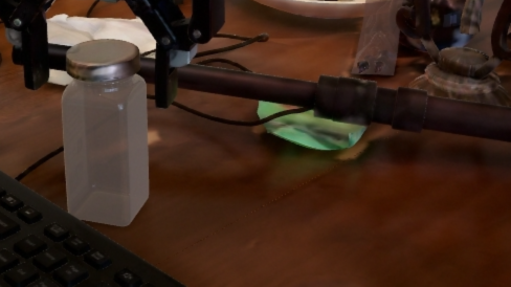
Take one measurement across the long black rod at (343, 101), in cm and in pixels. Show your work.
True span ≈ 3.1 cm
Edges: (341, 122), (347, 77)
Apparent span = √((347 − 341)² + (122 − 77)²) = 45 px
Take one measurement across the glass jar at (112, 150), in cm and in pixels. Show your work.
True span ≈ 5.4 cm
Edges: (63, 152), (147, 149)
Apparent span = √((147 − 63)² + (152 − 149)²) = 84 px
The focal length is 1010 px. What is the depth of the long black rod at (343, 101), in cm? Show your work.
Depth = focal length × true span ÷ apparent span = 1010 × 3.1 ÷ 45 = 69.6 cm
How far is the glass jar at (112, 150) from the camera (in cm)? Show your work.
Depth = focal length × true span ÷ apparent span = 1010 × 5.4 ÷ 84 = 64.9 cm
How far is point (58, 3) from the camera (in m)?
1.019
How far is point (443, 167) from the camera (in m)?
0.696
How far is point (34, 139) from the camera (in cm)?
73.9
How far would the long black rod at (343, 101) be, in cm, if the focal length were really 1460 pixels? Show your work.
Depth = focal length × true span ÷ apparent span = 1460 × 3.1 ÷ 45 = 100.6 cm
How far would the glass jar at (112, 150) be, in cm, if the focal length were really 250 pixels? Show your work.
Depth = focal length × true span ÷ apparent span = 250 × 5.4 ÷ 84 = 16.1 cm
